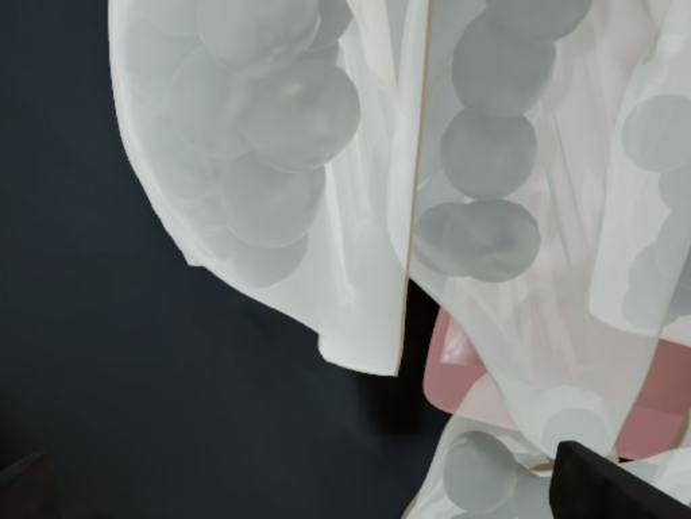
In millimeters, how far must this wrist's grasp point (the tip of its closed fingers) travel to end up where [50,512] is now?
45

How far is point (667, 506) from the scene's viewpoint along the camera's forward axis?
0.08 metres

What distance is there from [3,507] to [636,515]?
90 mm

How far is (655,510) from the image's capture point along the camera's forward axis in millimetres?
78

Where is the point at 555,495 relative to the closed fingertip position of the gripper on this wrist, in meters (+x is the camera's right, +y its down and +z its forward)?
(0.045, 0.004, 0.001)

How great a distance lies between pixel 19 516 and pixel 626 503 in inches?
3.56

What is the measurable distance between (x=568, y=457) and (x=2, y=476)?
3.62 inches

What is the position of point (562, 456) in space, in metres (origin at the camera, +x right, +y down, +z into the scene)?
(0.038, 0.035, 0.105)

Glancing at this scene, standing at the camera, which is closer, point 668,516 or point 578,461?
point 668,516

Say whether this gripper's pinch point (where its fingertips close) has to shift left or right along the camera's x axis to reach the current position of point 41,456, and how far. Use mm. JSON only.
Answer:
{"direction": "left", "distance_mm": 45}

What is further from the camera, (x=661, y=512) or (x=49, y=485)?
(x=49, y=485)

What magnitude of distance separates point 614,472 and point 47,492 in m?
0.09

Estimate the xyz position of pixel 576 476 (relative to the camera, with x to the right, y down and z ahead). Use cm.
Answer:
(3.9, 3.6, 9.8)

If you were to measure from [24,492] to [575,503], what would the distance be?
0.09 metres

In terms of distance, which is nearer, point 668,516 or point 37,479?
point 668,516

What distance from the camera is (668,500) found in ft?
0.27

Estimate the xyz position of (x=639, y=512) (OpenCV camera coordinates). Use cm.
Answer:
(4.0, 3.4, 8.0)

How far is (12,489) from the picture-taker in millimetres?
89

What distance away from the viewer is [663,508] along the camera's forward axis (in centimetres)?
7.9

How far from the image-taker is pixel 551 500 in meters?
0.11

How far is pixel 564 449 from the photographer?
0.338ft

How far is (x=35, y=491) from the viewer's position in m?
0.10

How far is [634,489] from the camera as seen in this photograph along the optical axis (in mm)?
84

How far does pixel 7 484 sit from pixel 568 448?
0.295ft
